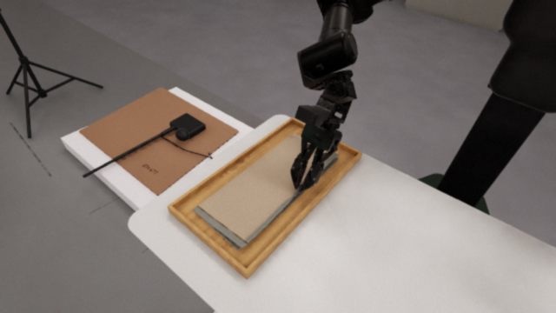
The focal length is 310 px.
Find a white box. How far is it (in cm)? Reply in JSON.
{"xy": [125, 189], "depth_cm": 169.3}
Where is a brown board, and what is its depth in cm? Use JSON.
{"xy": [166, 162], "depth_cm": 183.9}
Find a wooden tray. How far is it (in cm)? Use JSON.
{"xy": [283, 234], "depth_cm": 70.5}
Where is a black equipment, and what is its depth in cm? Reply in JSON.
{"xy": [194, 127], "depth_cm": 200.2}
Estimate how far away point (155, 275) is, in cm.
145.6
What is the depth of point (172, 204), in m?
0.75
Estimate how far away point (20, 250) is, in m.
1.51
